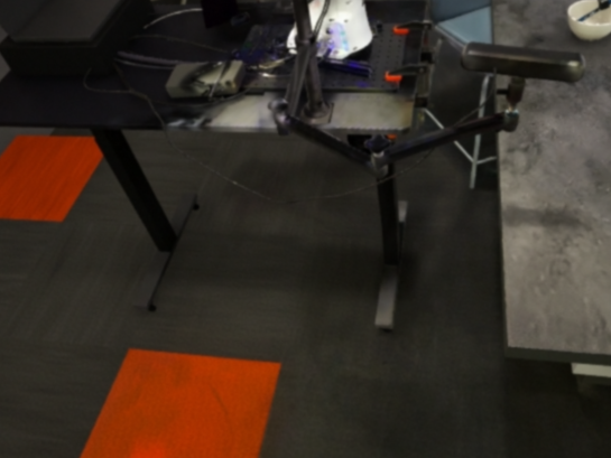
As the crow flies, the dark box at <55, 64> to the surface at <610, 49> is 4.9 ft.
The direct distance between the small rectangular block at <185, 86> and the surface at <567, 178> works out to 3.1 ft.
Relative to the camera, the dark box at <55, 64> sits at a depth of 5.2 ft.
